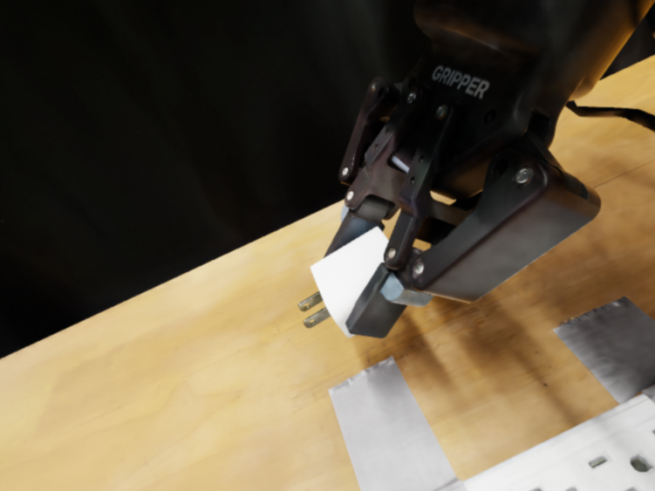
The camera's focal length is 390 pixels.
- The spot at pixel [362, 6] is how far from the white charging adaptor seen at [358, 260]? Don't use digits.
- thirty centimetres
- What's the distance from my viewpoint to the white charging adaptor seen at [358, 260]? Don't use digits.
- nineteen centimetres
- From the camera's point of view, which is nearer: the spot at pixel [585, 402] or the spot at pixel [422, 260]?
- the spot at pixel [422, 260]
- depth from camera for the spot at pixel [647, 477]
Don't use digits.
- fourteen centimetres
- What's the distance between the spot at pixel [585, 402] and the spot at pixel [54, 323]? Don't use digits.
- fifty-four centimetres
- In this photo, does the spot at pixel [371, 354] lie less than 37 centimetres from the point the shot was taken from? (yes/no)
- yes
